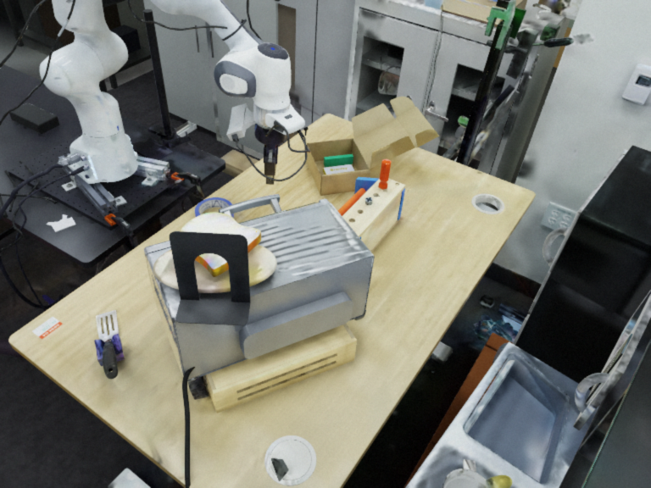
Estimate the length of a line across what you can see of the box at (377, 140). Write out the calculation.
Real size ~ 37.9 cm
Edge pixels: (312, 177), (422, 115)
Size in pixels = sqrt((422 - 312)**2 + (177 - 115)**2) = 126 px
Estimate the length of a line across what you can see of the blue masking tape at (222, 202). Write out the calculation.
Real size ~ 8.9 cm
Edge pixels: (195, 209), (226, 199)
Size in pixels = sqrt((226 - 195)**2 + (209 - 199)**2) = 33 px
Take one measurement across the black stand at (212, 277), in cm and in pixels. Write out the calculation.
Real size ~ 11.9 cm
Edge pixels: (177, 279), (249, 276)
Size in pixels = sqrt((249 - 177)**2 + (279 - 276)**2) = 72 px
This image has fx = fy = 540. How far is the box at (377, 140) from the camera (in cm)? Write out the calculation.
Depth = focal length * real size / size in pixels = 540 * 37.9 / 126 = 162.4 cm
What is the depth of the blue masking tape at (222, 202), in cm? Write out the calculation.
Depth = focal length * real size / size in pixels = 540 * 8.9 / 33 = 145.6 cm
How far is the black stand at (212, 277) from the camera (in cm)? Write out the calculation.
Depth = focal length * real size / size in pixels = 540 * 11.9 / 72 = 89.2 cm
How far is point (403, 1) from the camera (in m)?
2.084
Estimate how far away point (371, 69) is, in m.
2.502
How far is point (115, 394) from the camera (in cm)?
106.2
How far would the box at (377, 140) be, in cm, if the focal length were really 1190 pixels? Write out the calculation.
Depth = focal length * real size / size in pixels = 1190 * 37.9 / 126 = 357.9 cm
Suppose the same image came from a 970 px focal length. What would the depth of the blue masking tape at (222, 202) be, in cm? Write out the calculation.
Depth = focal length * real size / size in pixels = 970 * 8.9 / 33 = 261.6 cm
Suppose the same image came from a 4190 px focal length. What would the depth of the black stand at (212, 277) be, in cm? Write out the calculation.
Depth = focal length * real size / size in pixels = 4190 * 11.9 / 72 = 692.5 cm
